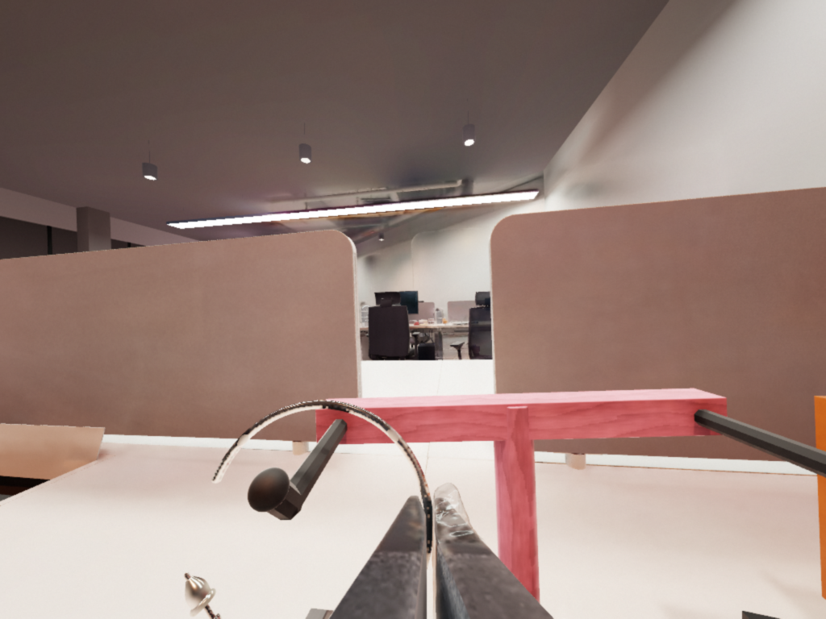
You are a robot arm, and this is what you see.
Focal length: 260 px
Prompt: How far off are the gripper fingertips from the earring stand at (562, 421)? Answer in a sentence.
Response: It measures 2.0 inches.

